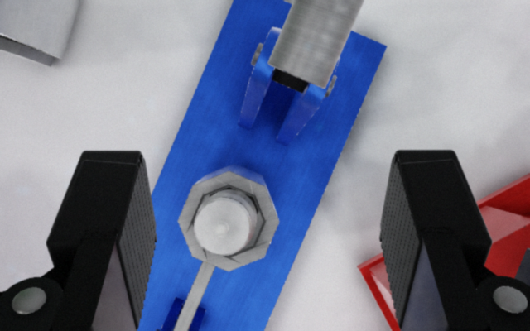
how much do we shift the wrist sideways to center the fingers on the point at <69, 127>
Use millimeters.

left: 98

Is the point at <1, 170> right of the gripper or left of it?

left

How much approach distance remains between the fingertips and the canister in millimeters?

70

what is distance of the point at <263, 80> to the camera
Use millimeters.

198

Relative to the gripper, is the canister on the left? Answer yes or no.

Yes

Relative to my fingertips, how far to the side is the point at <263, 80> in millimeters?

left: 1

